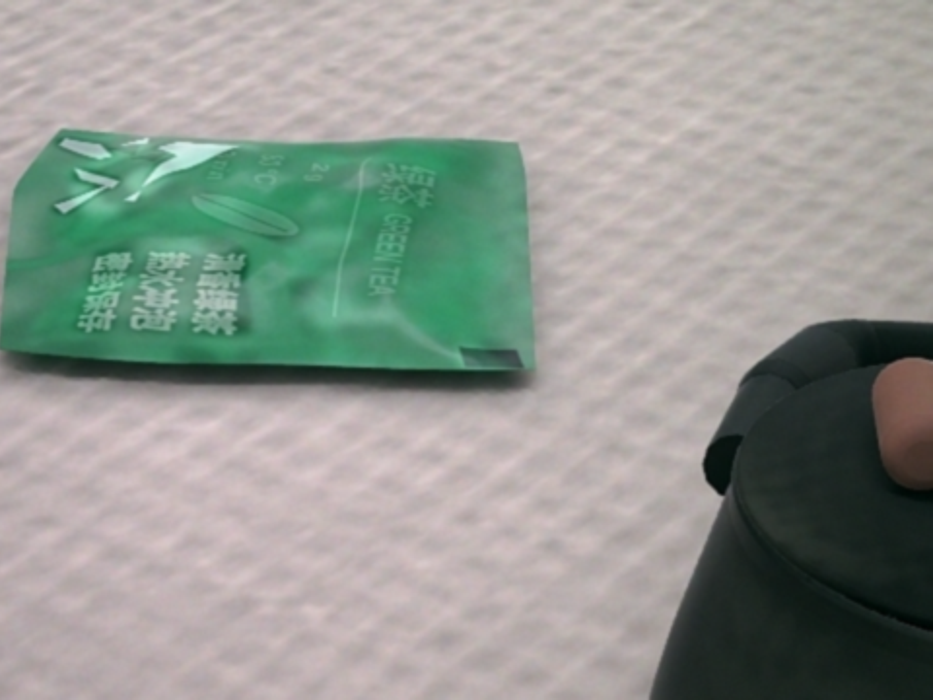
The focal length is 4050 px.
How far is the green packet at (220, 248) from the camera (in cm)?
73.6
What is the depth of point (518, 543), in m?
0.662
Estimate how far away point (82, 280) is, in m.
0.721
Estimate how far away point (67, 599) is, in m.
0.641
